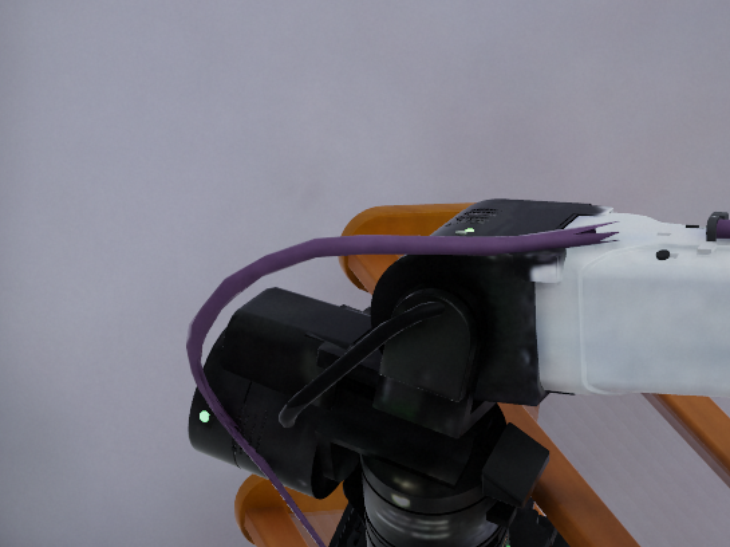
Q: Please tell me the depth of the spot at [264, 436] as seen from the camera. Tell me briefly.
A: Roughly 100.6 cm.
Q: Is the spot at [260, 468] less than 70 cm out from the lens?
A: no
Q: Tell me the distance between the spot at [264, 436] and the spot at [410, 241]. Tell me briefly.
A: 11.7 cm or so.
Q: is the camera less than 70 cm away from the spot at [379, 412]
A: no
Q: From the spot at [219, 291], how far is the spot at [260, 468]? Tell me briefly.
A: My estimate is 8.9 cm.
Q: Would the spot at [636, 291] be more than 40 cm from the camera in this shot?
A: yes
